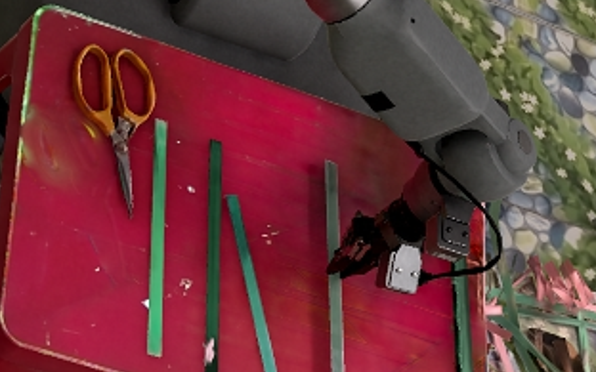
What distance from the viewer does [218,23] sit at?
270.2cm

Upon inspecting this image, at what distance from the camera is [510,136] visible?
2.065 meters

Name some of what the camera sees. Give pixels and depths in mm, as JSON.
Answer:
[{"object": "orange handled scissors", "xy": [128, 121], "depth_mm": 2286}, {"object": "light green strip", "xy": [155, 229], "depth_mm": 2248}, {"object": "green strip scraps", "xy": [510, 323], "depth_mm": 3083}, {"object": "teal green strip", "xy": [264, 338], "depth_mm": 2265}]

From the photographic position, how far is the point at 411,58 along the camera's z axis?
77.84 inches

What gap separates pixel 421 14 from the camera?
6.517ft

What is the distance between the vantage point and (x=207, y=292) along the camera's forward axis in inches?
88.56

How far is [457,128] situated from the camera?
6.751 feet

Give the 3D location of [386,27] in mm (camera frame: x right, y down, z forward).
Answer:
(87, -155, 1960)

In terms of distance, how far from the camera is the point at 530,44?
348.7cm

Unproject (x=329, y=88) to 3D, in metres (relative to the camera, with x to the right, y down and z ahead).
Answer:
(0.044, -0.137, 2.818)

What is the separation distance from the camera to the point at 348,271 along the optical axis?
2.319 m
